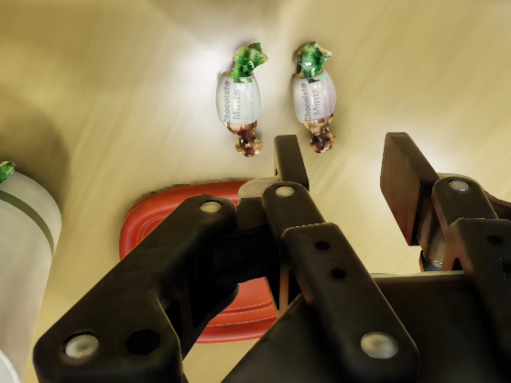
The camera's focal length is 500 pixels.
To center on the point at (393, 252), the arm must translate right.
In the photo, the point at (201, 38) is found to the left of the gripper.
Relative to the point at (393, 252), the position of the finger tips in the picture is higher.
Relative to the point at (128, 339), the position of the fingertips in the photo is higher.
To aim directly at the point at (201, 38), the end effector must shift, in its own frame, up.
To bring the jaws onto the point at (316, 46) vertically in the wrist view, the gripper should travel 2 centimetres up.
